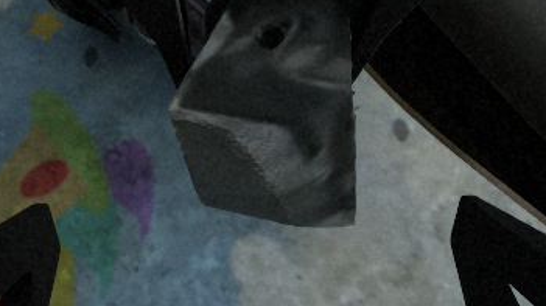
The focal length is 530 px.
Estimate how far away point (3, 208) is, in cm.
26.4
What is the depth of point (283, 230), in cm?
25.3
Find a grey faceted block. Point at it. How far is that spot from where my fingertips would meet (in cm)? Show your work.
Where the fingertips would meet: pixel (256, 220), depth ~ 11.9 cm
Grey faceted block: pixel (265, 66), depth ~ 14.5 cm
Ahead = object depth - fingertip depth = 14.5 - 11.9 = 2.6 cm
Right of the fingertips ~ 0.2 cm
Down from the fingertips ~ -3.8 cm
Distance = sqrt(ahead**2 + right**2 + down**2) = sqrt(2.6**2 + 0.2**2 + (-3.8)**2) = 4.6 cm
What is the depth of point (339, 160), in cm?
16.1
